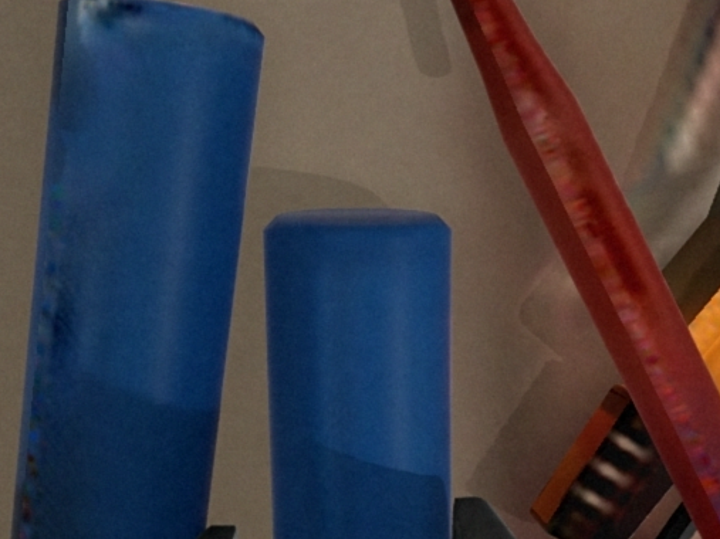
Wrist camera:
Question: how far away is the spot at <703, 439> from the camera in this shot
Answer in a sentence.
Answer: It's 10.6 centimeters away.

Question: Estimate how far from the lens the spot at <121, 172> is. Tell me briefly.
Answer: Looks like 9.8 centimeters.

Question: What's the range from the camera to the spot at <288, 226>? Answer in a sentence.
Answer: It's about 10.7 centimeters away.

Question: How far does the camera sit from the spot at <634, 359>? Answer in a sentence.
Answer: It's 10.7 centimeters away.

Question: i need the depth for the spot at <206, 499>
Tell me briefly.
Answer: Somewhere near 11.0 centimeters.

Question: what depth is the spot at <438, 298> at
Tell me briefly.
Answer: Around 10.8 centimeters.

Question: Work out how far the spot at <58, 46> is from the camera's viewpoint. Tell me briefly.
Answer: About 10.1 centimeters from the camera.

